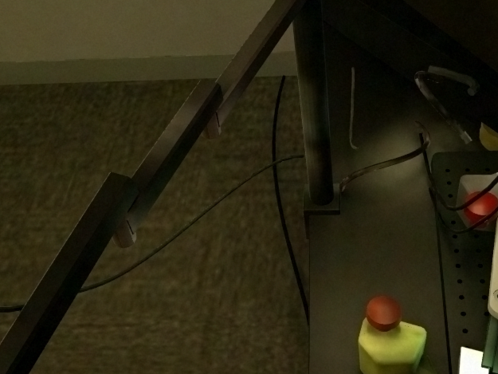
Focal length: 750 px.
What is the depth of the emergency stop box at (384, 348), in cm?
80.4
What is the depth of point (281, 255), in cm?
212.2
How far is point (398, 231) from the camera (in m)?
0.98
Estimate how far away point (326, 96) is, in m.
0.88
